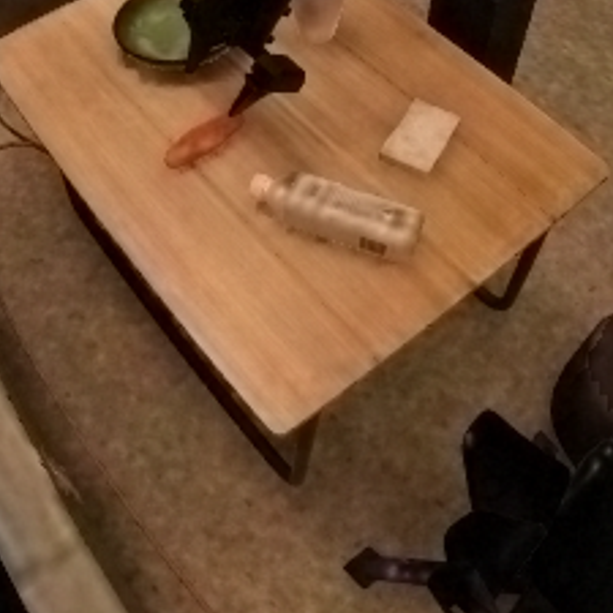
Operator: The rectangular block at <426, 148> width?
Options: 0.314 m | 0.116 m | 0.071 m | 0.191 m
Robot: 0.071 m
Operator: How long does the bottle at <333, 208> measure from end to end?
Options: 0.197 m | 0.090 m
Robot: 0.197 m
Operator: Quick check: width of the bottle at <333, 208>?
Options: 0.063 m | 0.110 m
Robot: 0.063 m
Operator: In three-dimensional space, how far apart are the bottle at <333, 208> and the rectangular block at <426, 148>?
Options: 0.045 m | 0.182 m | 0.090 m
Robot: 0.182 m
